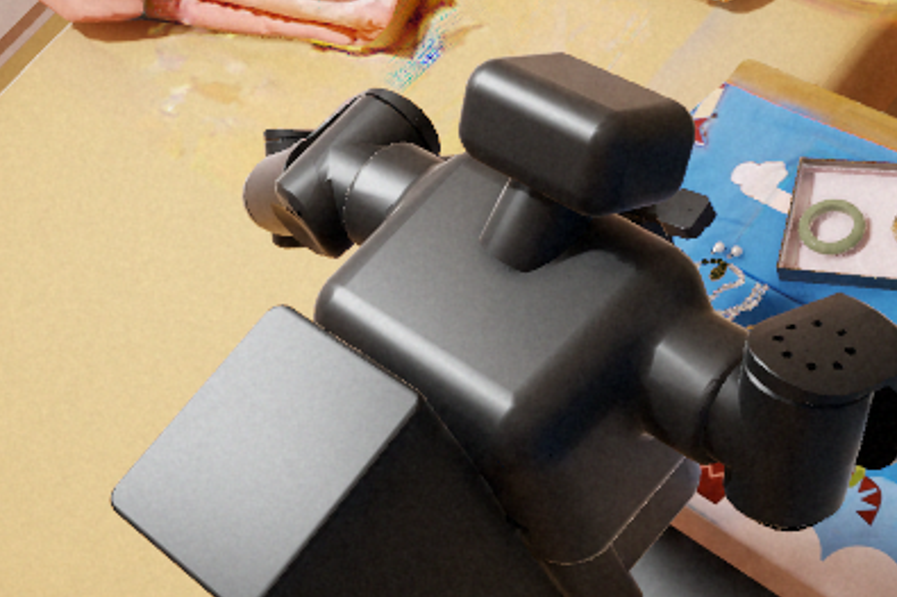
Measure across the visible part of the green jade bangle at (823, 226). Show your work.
Actual span ≈ 8.0 cm
Endpoints: (799, 226), (864, 226)
Span in the image = 864 - 799 = 65 px
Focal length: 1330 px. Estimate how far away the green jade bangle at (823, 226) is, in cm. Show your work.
Distance from the camera = focal length × actual span / span in the image = 1330 × 8.0 / 65 = 163.7 cm
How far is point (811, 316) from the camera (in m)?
0.89
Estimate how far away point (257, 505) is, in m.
0.84
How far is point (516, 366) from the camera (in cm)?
92.0
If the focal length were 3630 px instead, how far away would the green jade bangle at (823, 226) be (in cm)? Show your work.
Distance from the camera = focal length × actual span / span in the image = 3630 × 8.0 / 65 = 446.8 cm
